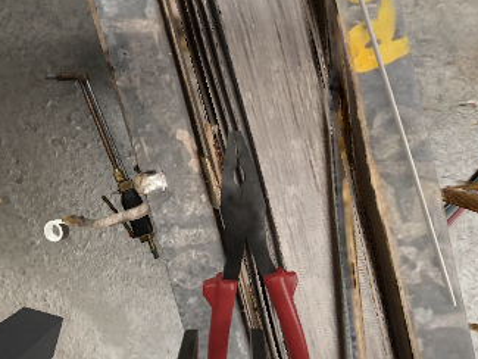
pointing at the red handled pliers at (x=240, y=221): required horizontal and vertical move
9 millimeters right / 67 millimeters up.
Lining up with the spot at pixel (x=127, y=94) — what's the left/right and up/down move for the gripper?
60 millimeters left / 142 millimeters up.
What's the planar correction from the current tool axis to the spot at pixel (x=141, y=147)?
51 millimeters left / 110 millimeters up.
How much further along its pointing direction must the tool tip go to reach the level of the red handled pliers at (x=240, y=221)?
About 9 millimeters.
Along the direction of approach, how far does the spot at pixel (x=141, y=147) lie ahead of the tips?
About 20 millimeters.
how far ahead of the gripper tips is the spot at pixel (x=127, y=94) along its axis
About 20 millimeters.
